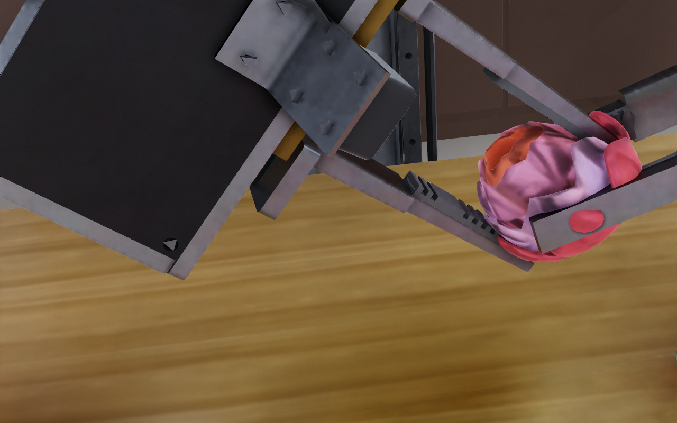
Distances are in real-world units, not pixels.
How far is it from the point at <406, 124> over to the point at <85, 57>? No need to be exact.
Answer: about 65 centimeters
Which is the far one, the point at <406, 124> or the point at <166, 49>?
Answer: the point at <406, 124>
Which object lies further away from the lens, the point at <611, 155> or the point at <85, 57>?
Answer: the point at <611, 155>
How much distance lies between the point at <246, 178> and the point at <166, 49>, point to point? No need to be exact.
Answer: about 5 centimeters
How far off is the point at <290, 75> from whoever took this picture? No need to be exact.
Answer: about 30 centimeters
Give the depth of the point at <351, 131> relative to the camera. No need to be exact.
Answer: about 28 centimeters
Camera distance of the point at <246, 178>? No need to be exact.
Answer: about 32 centimeters
